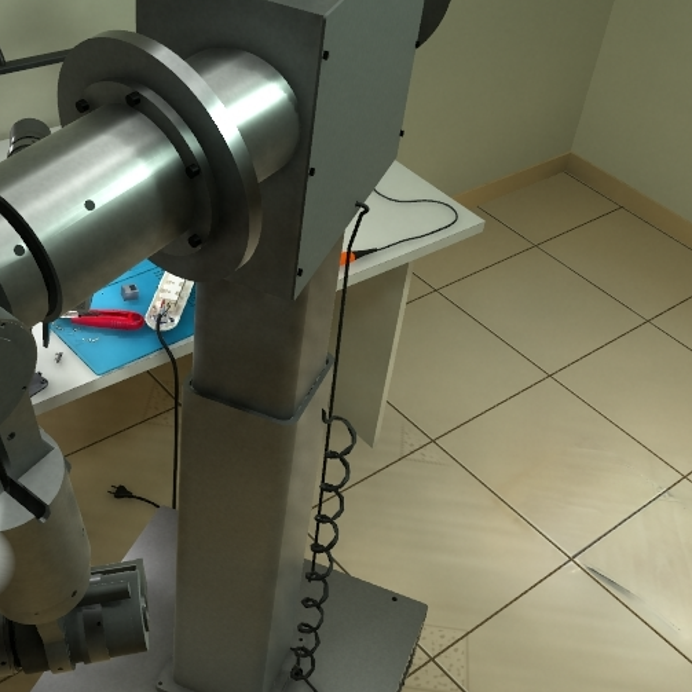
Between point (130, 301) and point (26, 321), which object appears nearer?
point (26, 321)

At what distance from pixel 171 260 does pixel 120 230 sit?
0.470 feet

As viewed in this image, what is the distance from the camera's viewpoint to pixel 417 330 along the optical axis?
123.76 inches

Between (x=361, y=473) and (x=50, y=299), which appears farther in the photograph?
(x=361, y=473)

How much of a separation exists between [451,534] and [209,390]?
139.0cm

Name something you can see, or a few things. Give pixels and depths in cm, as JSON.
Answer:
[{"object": "red utility knife", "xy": [119, 322], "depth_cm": 178.0}]

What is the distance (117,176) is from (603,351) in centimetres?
255.7

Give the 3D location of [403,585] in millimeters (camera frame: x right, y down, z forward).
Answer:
(130, 540, 2424)

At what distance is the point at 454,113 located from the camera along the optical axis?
10.998 feet

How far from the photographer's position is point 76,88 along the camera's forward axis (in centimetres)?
88.9

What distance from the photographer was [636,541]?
8.575 feet

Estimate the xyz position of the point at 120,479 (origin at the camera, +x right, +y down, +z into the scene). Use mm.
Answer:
(-537, 318, 2562)

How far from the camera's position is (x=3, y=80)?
2250 millimetres

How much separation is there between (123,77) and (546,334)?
249.5 cm

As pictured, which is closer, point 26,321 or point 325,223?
point 26,321

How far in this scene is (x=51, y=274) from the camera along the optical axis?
2.564 ft

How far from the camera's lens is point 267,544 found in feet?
4.62

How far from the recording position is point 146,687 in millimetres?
1692
